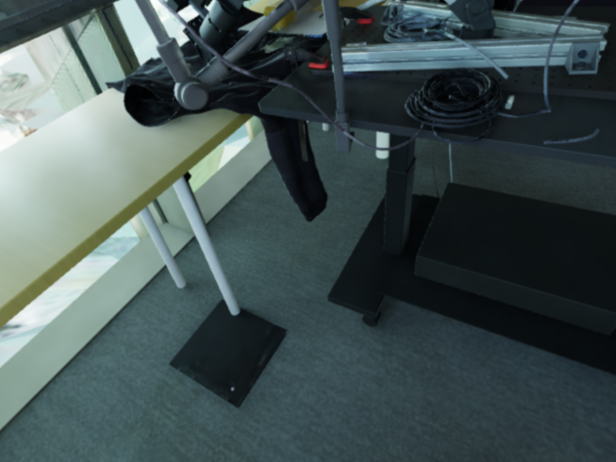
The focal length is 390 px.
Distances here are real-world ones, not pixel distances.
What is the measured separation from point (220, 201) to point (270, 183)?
0.243 metres

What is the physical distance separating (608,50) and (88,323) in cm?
156.3

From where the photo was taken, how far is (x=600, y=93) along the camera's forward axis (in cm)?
61.8

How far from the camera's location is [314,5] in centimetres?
116.9

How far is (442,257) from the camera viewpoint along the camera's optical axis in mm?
1116

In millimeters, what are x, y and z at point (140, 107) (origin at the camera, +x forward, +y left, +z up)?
(842, 378, 279)

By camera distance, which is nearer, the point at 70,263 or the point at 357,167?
the point at 70,263

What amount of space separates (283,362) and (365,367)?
0.237 meters

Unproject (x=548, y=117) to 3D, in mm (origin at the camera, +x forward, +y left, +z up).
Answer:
(604, -364, 173)

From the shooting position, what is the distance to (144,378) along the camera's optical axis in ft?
3.810

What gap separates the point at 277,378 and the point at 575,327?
79.1 cm

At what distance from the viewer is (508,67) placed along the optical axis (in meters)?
0.707

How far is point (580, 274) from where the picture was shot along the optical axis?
103.2 cm

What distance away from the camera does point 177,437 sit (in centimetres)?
103.6

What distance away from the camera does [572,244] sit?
3.612ft

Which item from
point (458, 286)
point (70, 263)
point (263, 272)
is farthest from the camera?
point (263, 272)

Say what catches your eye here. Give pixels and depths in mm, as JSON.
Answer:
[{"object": "coiled black cable", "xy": [468, 78], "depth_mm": 642}]

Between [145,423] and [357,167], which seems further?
[357,167]
